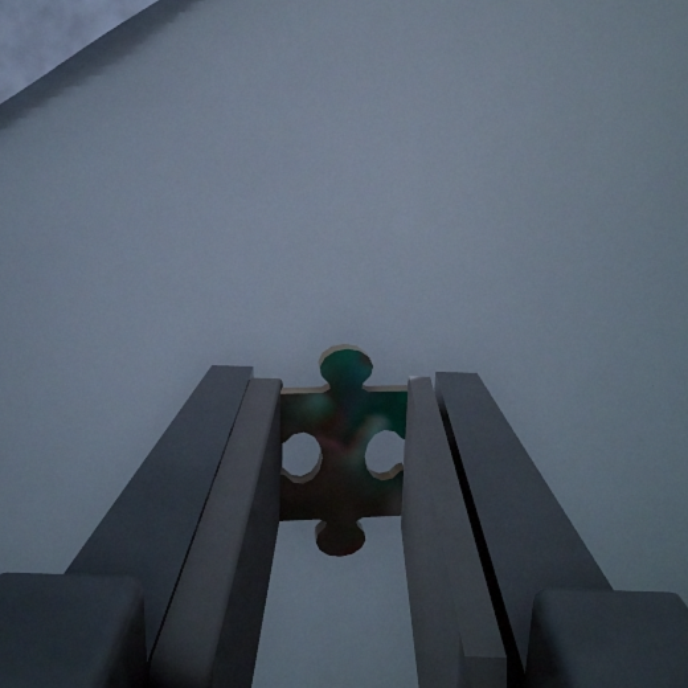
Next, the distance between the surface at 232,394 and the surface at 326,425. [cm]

1.0 centimetres

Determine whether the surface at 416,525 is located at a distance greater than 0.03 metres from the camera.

yes

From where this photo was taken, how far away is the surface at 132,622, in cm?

3.5 centimetres

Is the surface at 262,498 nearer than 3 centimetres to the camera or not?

no

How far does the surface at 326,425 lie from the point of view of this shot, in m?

0.077 metres

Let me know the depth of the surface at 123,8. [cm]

11.7 centimetres

